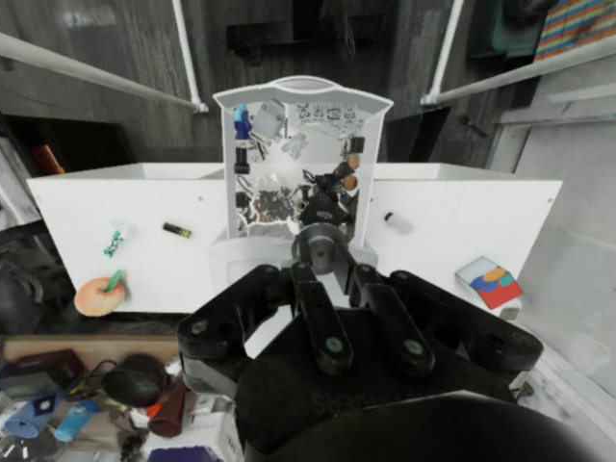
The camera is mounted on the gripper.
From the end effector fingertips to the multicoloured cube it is 39 cm.
